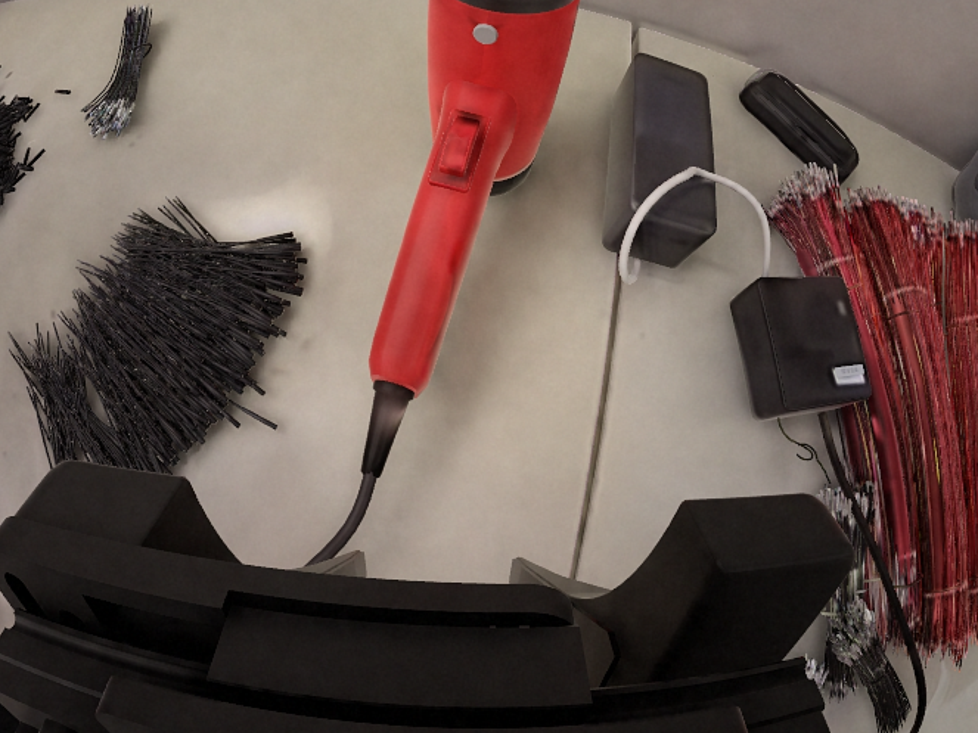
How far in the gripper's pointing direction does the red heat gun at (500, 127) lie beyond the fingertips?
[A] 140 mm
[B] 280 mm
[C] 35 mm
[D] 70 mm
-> A
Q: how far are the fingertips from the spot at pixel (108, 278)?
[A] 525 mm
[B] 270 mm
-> B
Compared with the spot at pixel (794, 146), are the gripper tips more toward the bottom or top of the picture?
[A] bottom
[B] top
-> A
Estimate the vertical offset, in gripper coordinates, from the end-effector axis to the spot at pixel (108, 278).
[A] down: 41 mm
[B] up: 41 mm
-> B
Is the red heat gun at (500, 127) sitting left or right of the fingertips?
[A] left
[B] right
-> B
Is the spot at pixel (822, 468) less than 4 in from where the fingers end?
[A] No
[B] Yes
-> A
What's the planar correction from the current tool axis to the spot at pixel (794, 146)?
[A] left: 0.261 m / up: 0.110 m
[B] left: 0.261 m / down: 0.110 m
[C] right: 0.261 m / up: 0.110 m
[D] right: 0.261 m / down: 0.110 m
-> C
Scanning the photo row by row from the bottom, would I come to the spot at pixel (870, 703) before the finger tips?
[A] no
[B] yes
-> B
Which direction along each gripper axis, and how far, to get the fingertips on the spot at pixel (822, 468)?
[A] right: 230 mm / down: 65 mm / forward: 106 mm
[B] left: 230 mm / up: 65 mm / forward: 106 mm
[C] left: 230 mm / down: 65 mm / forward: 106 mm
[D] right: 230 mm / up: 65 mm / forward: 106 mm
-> A
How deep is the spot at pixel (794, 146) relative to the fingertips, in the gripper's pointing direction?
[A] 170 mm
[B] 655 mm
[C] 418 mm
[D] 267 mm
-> D
